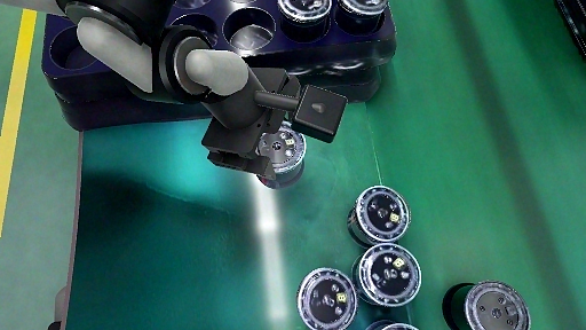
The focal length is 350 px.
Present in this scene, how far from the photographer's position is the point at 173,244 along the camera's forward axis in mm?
492

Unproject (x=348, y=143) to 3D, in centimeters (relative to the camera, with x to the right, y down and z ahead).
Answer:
(8.7, -3.3, 54.5)

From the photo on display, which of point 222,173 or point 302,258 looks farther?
point 222,173

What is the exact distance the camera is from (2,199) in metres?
1.29

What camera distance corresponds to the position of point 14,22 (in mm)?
1581

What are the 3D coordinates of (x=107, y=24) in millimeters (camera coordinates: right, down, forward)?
(-114, -86, 214)

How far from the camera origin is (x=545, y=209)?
512 millimetres

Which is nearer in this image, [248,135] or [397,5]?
[248,135]

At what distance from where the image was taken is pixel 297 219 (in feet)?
1.65

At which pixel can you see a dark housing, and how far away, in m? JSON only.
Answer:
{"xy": [396, 265], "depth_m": 0.412}

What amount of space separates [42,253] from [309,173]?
3.849 feet

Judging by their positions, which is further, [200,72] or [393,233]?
[393,233]

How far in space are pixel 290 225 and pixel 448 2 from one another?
508 mm

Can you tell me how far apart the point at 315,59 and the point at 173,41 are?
282mm

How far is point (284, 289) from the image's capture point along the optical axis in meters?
0.47

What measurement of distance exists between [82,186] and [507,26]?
2.503 ft

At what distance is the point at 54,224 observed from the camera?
4.125ft

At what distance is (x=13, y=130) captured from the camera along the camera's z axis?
4.558 feet
